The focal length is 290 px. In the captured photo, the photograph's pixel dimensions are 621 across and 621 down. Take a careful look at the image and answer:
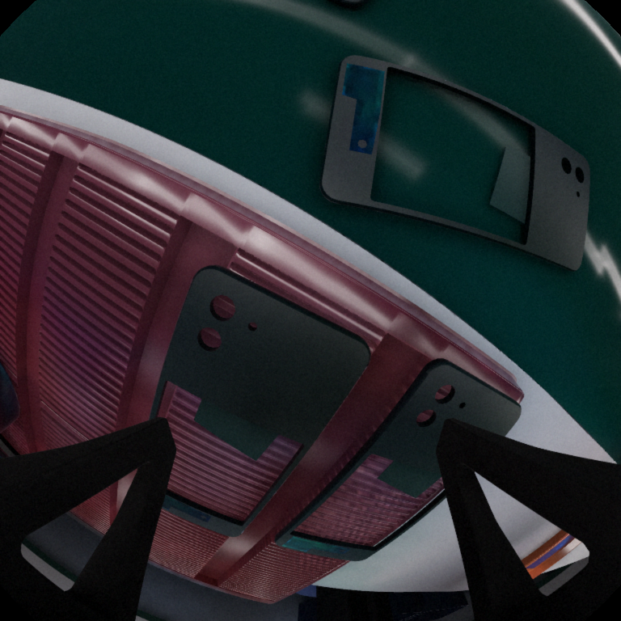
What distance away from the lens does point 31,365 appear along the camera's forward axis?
0.125 meters

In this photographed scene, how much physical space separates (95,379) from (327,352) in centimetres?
12.2

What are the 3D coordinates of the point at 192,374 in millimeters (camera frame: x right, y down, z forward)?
(-49, 26, 108)

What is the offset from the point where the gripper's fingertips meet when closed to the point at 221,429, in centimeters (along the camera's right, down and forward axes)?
(-3.9, 1.7, 4.3)

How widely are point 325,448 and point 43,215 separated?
7.83 inches

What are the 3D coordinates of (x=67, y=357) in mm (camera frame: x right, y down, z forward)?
(-132, 26, 114)

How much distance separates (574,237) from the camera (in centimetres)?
11.1

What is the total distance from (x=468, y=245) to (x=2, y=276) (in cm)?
26.6

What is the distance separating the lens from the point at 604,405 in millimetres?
155

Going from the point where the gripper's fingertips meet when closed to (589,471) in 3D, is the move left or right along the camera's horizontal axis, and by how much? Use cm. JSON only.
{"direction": "right", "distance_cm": 4.9}

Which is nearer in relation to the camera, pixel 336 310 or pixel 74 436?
pixel 336 310

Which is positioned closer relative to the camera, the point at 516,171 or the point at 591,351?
the point at 516,171

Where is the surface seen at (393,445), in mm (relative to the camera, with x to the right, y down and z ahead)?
(38, 62, 118)

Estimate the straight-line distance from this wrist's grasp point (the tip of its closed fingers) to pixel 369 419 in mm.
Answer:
64

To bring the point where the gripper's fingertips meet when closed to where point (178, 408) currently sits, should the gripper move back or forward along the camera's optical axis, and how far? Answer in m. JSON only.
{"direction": "forward", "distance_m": 0.042}

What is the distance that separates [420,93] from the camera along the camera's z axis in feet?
0.330

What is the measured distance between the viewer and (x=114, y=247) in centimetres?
10.0

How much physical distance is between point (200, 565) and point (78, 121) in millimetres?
340

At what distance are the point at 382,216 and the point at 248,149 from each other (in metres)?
0.066

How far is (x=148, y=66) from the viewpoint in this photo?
0.093 m

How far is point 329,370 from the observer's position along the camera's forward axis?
107 mm

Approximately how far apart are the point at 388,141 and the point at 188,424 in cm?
16.1

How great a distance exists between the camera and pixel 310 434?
0.116 meters

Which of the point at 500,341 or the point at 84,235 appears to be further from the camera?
the point at 500,341

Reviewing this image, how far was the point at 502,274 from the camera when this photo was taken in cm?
12.4
